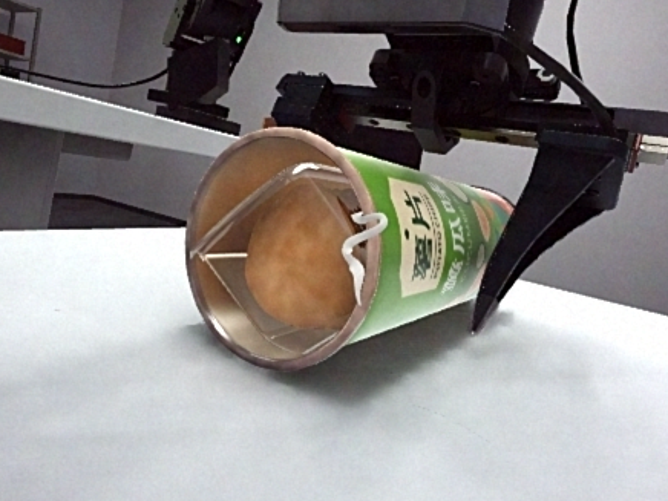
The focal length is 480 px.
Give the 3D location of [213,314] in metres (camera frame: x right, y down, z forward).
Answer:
(-0.038, 0.020, 0.150)

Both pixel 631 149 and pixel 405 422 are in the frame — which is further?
pixel 631 149

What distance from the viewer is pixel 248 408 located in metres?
0.12

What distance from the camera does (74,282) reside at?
0.586 ft

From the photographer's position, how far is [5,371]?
4.20 inches

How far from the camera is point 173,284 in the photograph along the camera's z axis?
206 mm

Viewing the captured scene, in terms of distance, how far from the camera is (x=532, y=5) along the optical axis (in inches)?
8.28

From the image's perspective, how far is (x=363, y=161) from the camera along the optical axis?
0.14 metres

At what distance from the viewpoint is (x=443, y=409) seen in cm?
14.2

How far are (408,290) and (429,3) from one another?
82mm

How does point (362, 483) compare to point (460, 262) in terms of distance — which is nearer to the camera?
point (362, 483)

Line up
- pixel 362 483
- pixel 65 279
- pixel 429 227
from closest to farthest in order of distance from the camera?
pixel 362 483, pixel 429 227, pixel 65 279

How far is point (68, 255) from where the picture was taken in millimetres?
216

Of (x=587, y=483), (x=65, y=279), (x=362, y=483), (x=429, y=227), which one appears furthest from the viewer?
(x=65, y=279)

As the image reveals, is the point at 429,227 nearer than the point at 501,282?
Yes

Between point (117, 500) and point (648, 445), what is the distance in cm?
14.2

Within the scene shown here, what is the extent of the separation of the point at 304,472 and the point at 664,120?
175mm

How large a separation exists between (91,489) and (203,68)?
467mm

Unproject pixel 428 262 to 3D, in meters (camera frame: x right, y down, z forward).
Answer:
(0.029, 0.003, 0.155)

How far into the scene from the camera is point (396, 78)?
0.22 meters

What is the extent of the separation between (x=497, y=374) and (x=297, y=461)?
0.338 ft

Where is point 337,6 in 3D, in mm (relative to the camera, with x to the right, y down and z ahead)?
(1, -77, 147)

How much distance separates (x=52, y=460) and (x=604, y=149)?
6.86 inches
